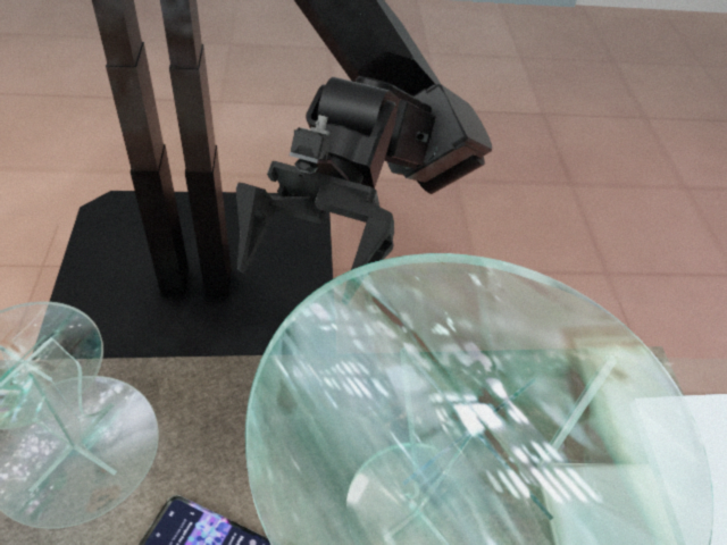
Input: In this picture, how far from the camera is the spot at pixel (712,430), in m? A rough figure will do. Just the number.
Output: 0.43
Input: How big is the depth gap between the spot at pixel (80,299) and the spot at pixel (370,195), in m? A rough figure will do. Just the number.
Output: 0.80
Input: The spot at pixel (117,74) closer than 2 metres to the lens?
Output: Yep.
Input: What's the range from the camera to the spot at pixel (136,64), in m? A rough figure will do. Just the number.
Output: 0.98
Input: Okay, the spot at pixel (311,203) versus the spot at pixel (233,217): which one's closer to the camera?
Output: spot at pixel (311,203)
